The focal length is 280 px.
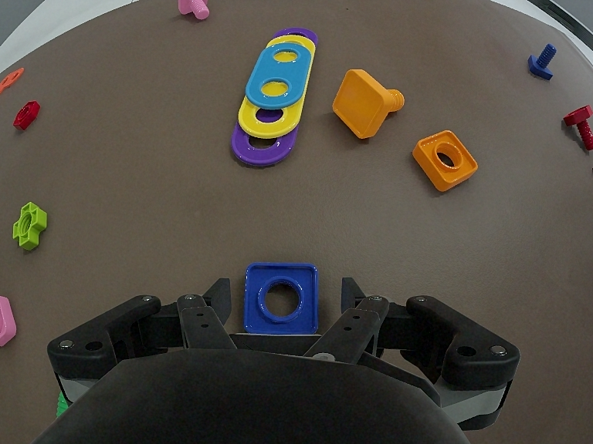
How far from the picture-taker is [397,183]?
0.20 meters

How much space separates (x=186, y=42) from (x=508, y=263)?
416 millimetres

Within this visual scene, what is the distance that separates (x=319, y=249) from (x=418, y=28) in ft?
1.13

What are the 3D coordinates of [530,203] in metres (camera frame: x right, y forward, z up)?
(0.220, 0.198, 0.018)

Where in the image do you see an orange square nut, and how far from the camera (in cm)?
(441, 141), 20.8 cm

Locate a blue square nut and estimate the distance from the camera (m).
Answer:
(306, 325), 0.157 m

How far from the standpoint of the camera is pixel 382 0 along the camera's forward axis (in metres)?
0.33

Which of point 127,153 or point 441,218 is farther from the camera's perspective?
point 127,153

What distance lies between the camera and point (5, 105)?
28.1 cm

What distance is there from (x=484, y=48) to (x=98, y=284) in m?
0.54

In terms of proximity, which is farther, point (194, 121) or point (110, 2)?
point (110, 2)

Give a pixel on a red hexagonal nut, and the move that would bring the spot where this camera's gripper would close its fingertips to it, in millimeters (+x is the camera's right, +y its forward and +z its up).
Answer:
[19, 121], offset (-386, 76, 185)

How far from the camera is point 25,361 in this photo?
144 millimetres

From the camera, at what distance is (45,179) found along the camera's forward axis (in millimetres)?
212

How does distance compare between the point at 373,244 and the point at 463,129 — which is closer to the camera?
the point at 373,244

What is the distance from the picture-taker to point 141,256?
0.601 ft

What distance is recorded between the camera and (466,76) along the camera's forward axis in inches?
10.25

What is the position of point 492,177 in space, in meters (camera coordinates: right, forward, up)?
(0.176, 0.207, 0.040)

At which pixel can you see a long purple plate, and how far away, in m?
(256, 155), 0.208 m

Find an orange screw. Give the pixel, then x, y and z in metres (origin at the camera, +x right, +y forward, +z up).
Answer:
[369, 105], at (0.055, 0.194, 0.087)

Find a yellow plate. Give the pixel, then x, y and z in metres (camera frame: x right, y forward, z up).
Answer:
(248, 120), at (-0.039, 0.216, 0.083)

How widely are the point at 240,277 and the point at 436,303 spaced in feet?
0.40

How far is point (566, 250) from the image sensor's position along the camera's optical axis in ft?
0.59
